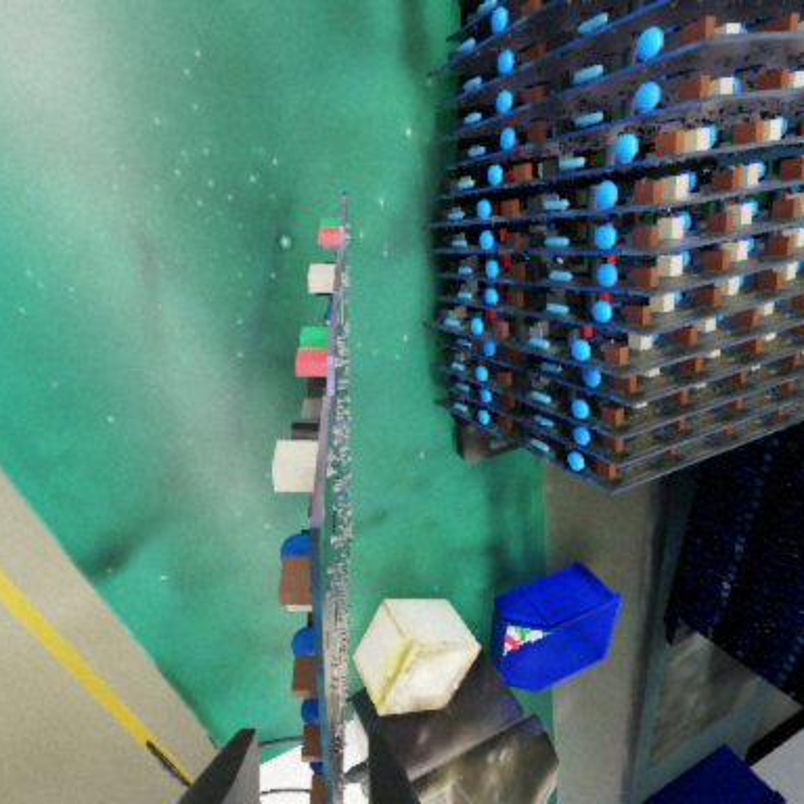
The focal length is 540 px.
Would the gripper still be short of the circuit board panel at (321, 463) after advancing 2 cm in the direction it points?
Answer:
Nope.
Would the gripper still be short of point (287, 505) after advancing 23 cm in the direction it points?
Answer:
Yep.
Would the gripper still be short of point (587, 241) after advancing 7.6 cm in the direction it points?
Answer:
Yep.
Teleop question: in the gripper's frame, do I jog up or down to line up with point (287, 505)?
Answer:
It's down.
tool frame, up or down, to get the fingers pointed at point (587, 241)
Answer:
It's up.
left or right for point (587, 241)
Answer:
Looks like right.
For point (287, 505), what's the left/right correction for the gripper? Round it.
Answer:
Probably 0.05 m left.
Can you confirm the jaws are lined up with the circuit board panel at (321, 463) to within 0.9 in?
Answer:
Nope.
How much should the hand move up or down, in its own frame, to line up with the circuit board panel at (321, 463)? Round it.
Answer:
It's 0.05 m up in the gripper's frame.
